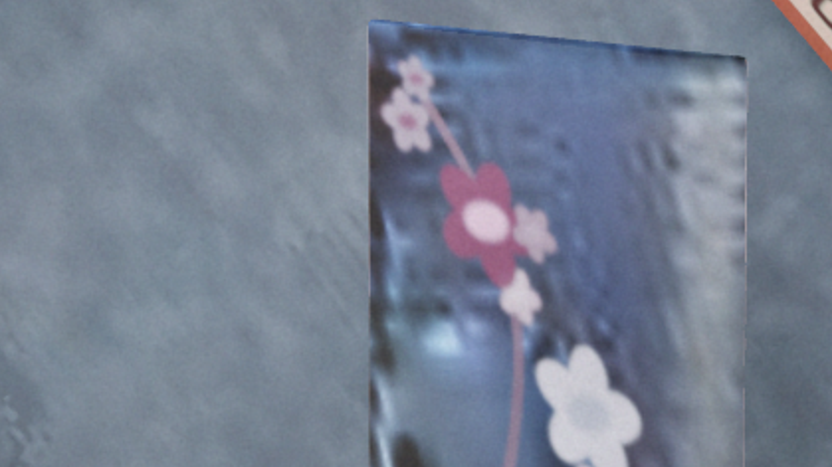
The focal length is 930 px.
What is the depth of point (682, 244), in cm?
13.1
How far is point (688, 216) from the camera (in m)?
0.13
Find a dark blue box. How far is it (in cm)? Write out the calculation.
Location: (502, 163)
Edge pixels: (368, 329), (744, 329)
Apparent span = 744 - 368 = 376 px
True span ≈ 5.3 cm
Distance from the camera = focal length · true span / apparent span = 930 · 5.3 / 376 = 13.1 cm
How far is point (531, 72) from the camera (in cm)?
13.3
